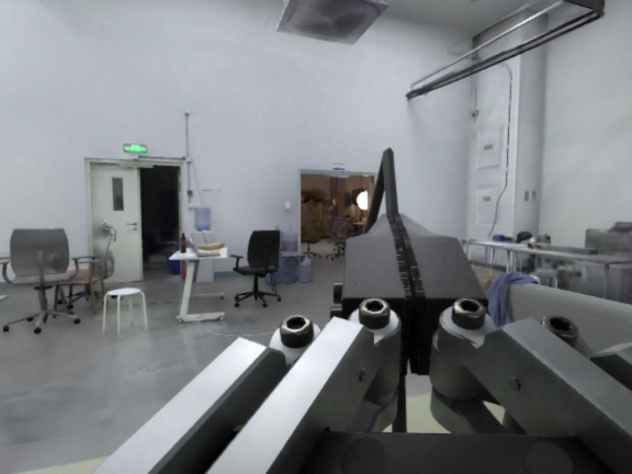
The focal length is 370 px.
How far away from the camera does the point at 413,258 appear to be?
82 millimetres

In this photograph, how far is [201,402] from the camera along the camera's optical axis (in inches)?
1.64

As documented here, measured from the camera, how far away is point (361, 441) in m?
0.042

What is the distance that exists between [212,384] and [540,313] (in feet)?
5.281

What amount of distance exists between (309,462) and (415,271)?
4.6 cm

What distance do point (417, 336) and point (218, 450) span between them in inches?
1.72

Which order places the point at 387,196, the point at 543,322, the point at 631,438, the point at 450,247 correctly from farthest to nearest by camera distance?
1. the point at 387,196
2. the point at 450,247
3. the point at 543,322
4. the point at 631,438

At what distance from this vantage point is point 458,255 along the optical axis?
82 mm

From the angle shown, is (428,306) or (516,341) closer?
(516,341)

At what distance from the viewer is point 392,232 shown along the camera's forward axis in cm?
9.8

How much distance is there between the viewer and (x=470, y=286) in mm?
71

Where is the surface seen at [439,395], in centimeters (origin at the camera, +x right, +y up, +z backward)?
(2.3, -2.9, -6.6)

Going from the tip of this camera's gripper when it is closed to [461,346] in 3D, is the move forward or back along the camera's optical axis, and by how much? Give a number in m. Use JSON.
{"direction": "back", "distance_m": 0.071}

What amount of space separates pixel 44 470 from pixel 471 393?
1594 mm

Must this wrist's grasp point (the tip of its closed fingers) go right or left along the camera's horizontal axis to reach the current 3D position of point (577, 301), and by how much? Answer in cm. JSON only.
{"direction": "right", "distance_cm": 90.2}

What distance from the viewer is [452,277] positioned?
74 mm

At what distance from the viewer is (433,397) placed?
68mm

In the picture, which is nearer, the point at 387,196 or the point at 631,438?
the point at 631,438

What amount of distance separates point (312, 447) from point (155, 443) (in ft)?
0.053

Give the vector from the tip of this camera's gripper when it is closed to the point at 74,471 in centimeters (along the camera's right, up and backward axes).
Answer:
(-76.2, -72.9, -107.5)

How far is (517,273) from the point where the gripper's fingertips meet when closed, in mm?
1724

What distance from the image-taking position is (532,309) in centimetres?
139.3

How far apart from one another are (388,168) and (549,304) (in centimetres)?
149.3

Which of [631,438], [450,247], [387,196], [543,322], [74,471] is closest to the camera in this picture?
[631,438]

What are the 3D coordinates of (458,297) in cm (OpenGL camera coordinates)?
(2.7, -1.2, -6.8)

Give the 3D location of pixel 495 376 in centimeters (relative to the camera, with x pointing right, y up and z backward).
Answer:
(2.6, -2.0, -5.2)

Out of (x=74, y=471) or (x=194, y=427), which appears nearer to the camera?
(x=194, y=427)
